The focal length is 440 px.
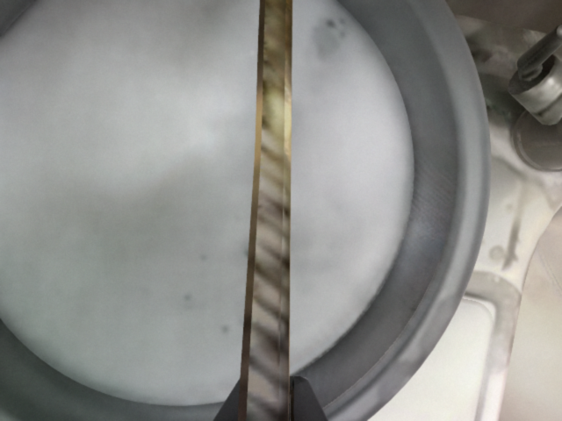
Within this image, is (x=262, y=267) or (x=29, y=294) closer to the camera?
(x=262, y=267)

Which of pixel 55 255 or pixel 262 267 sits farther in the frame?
pixel 55 255

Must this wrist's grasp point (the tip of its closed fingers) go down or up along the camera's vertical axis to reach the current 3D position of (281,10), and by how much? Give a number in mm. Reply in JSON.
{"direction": "up", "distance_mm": 90}

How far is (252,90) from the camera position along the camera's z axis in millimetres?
183

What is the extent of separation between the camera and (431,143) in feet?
0.564

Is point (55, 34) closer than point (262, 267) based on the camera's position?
No

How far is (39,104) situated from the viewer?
0.606 feet

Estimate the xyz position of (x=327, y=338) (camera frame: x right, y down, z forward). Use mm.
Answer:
(19, 52, 178)

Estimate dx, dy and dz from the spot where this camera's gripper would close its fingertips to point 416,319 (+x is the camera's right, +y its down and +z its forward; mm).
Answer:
(50, -3, 58)

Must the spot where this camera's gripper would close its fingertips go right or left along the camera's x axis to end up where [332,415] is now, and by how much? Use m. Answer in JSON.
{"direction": "right", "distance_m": 0.020}

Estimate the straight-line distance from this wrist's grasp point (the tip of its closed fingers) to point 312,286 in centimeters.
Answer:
8.5

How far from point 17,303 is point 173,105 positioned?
0.104 meters

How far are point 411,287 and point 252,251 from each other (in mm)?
100

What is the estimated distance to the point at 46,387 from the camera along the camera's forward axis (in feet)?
0.560

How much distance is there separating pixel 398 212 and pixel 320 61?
0.071 meters

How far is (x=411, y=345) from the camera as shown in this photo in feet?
0.503

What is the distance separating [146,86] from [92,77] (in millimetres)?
23

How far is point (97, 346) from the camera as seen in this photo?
0.179 meters

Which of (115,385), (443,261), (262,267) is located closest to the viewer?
(262,267)

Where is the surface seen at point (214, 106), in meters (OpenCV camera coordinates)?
(-0.028, -0.043, 0.183)

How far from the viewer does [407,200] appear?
0.181 meters

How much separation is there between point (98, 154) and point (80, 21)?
5.9 cm

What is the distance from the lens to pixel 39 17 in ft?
0.618

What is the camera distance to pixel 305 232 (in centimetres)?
18.0

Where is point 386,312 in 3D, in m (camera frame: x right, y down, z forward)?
(0.041, 0.039, 0.168)

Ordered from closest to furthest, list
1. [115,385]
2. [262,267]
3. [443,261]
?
[262,267] < [443,261] < [115,385]
